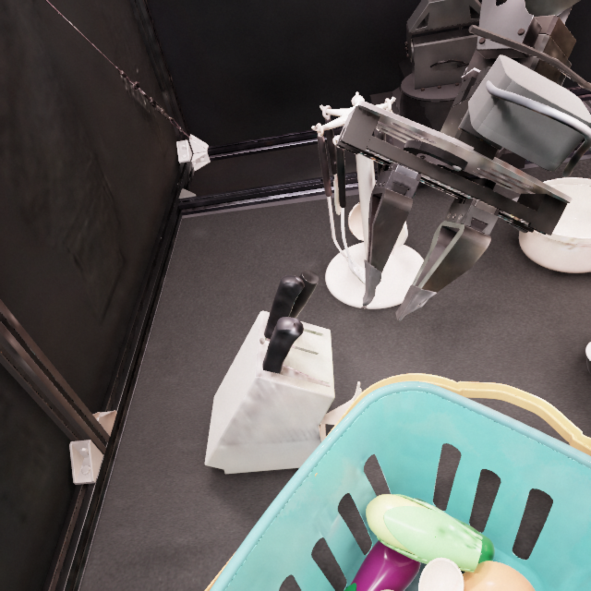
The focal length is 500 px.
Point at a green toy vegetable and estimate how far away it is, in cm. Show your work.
Pixel: (400, 512)
Endpoints: (412, 559), (434, 506)
Apparent span = sqrt((434 - 412)**2 + (559 - 506)**2) = 57 px
Physical span ~ 3.8 cm
Distance = focal length * physical span / apparent span = 500 * 3.8 / 57 = 33.3 cm
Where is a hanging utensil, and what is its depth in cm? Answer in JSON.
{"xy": [320, 138], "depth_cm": 48.2}
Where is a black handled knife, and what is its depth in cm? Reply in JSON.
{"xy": [283, 295], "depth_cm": 36.5}
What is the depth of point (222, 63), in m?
0.83
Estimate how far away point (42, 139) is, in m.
0.48
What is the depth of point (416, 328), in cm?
54.8
